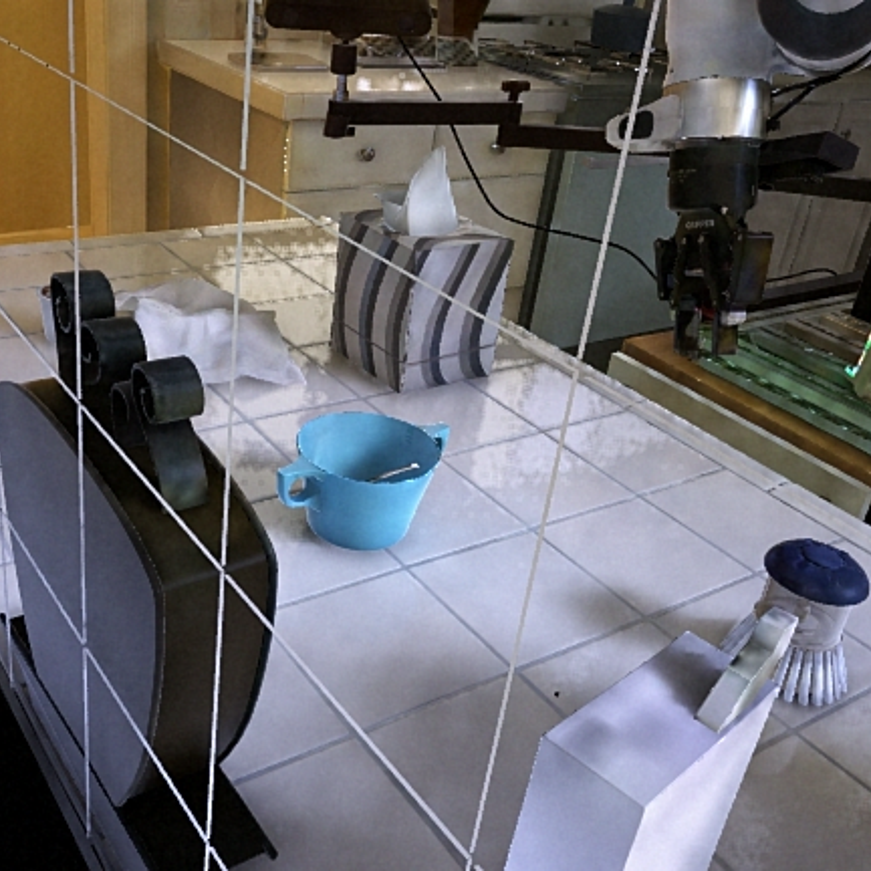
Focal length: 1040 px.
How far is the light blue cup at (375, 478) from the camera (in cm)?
69.3
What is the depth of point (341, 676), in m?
0.591
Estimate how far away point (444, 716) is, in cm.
57.1
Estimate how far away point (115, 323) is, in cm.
41.5
